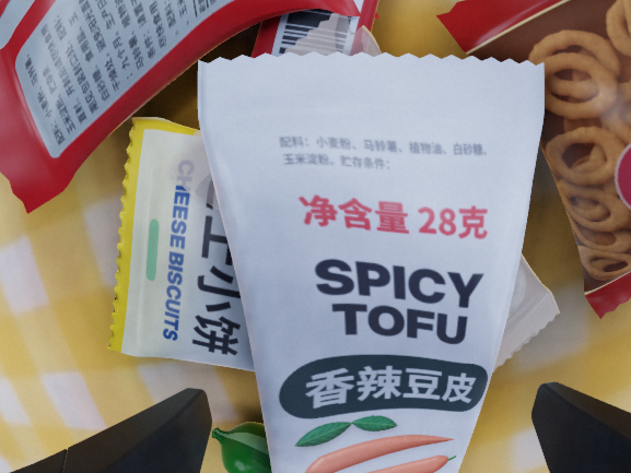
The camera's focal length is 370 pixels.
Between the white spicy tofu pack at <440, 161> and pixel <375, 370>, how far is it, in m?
~0.042 m
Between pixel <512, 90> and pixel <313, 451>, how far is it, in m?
~0.086 m
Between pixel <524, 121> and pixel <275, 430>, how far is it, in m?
~0.081 m
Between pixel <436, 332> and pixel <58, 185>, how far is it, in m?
~0.093 m
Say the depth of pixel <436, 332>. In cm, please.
~6.5 cm
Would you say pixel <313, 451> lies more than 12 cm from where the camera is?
nope
